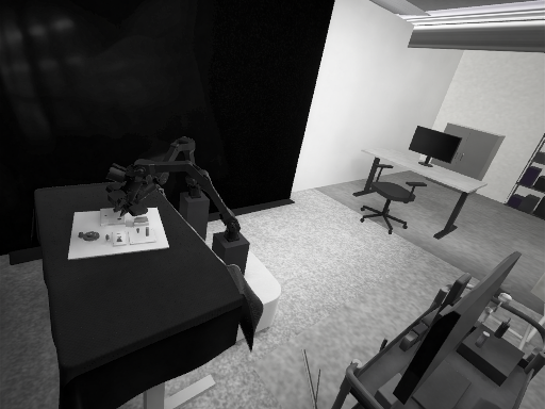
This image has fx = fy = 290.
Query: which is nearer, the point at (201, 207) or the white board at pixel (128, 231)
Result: The white board at pixel (128, 231) is in front.
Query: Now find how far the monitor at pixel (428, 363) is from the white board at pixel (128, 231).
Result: Somewhere around 1285 mm.
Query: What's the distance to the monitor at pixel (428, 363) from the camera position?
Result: 678 mm or so.
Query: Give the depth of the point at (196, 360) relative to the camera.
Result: Maybe 1122 mm.
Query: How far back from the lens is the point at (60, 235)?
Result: The camera is 1276 mm from the point at (60, 235).
